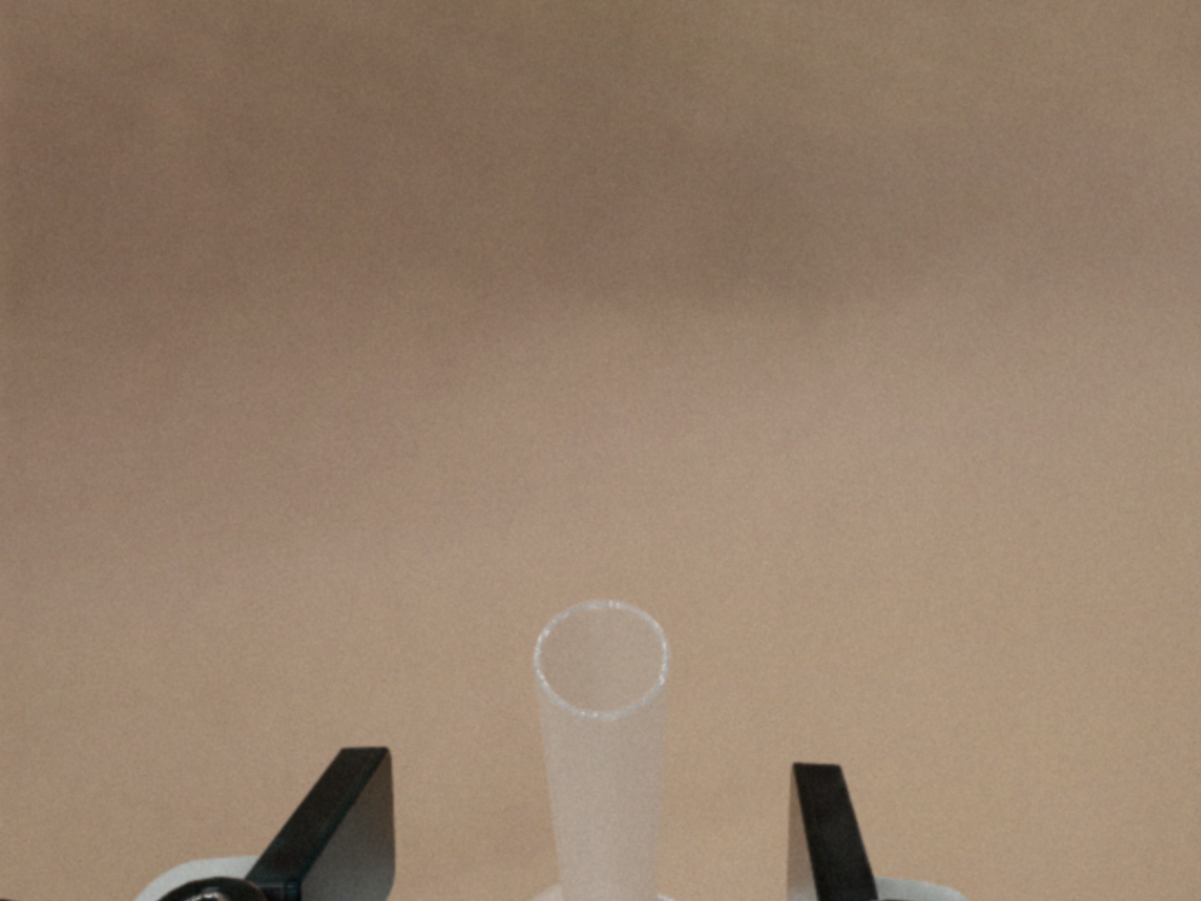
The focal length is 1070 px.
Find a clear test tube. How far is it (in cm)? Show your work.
Pixel: (617, 804)
Edges: (548, 777), (663, 777)
Span in pixels = 663 - 548 = 115 px
Real span ≈ 1.7 cm
Depth = focal length * real span / span in pixels = 1070 * 1.7 / 115 = 15.8 cm
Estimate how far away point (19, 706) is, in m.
0.264
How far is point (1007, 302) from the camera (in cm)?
36.8
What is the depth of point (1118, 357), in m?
0.373
